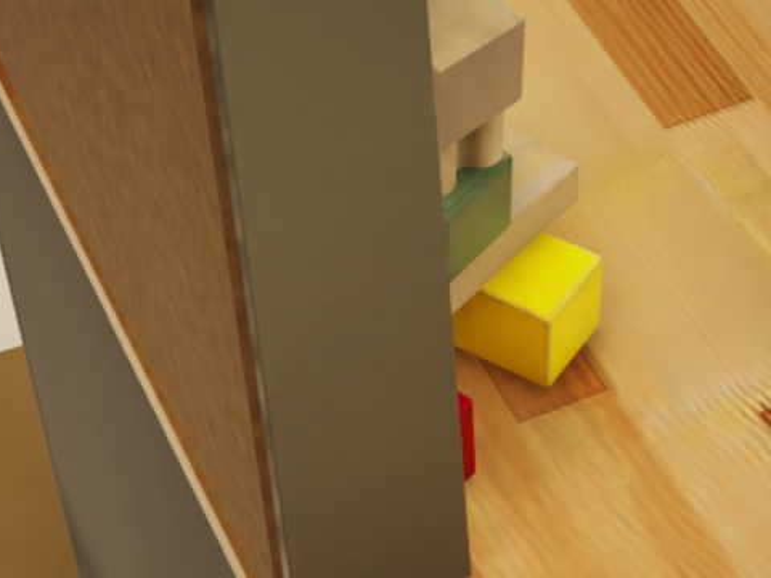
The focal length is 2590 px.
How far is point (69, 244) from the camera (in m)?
0.81
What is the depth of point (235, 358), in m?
0.60
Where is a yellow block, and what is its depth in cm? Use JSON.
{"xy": [538, 307], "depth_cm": 69.7}
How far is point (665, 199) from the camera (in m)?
0.76
